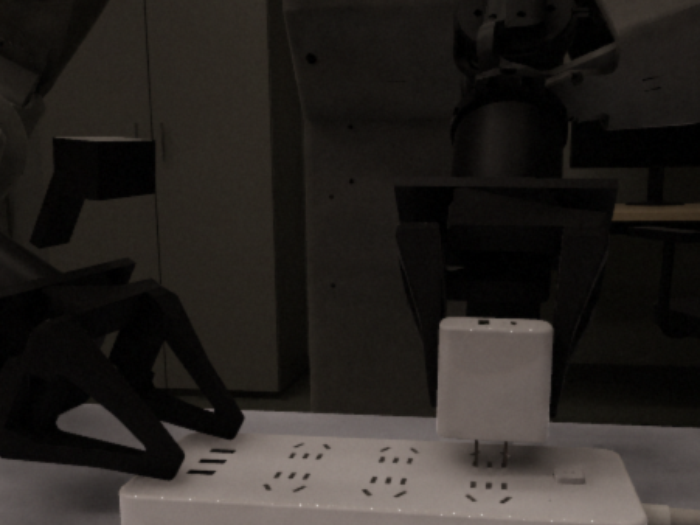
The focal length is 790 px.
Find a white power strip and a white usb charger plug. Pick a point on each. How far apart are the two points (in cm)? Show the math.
White power strip: at (410, 491), depth ≈ 32.4 cm
White usb charger plug: at (497, 356), depth ≈ 33.0 cm
Gap in the image plane ≈ 6.6 cm
Depth gap = 33.0 - 32.4 = 0.6 cm
Distance = √(gap in the image plane² + depth gap²) = √(6.6² + 0.6²) = 6.6 cm
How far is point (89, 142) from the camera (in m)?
0.32
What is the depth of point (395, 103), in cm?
64.5
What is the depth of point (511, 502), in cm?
31.2
